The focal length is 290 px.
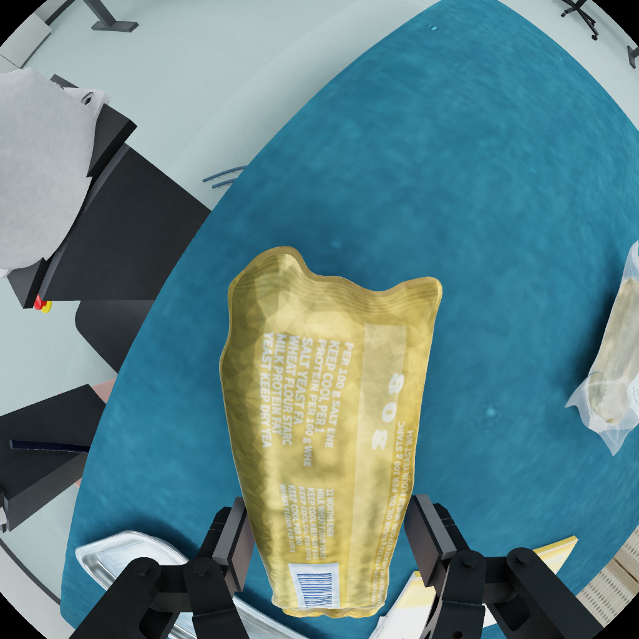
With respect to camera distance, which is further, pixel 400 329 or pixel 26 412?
pixel 26 412

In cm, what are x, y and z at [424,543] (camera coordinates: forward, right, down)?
(7.9, 3.8, 8.2)

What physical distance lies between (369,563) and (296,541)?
33 millimetres

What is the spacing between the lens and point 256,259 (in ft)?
0.274

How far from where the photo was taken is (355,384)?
80mm

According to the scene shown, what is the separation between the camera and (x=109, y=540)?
0.482 feet

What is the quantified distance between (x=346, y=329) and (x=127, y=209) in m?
0.224

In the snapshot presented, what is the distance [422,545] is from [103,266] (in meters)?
0.300

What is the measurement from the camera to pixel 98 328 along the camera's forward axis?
2.528 feet

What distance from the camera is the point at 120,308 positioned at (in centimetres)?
76.5

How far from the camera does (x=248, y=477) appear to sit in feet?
0.270

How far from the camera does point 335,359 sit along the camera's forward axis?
0.261ft

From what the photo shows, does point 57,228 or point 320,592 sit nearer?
point 320,592

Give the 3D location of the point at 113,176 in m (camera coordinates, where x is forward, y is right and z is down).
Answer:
(0.155, -0.150, -0.104)

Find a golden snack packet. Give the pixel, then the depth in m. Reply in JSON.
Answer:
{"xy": [343, 357], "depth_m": 0.079}

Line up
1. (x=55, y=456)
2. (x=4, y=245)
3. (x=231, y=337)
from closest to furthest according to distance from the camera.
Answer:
(x=231, y=337), (x=4, y=245), (x=55, y=456)

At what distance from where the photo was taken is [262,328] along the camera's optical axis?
0.079 metres

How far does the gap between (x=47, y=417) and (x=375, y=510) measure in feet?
2.044
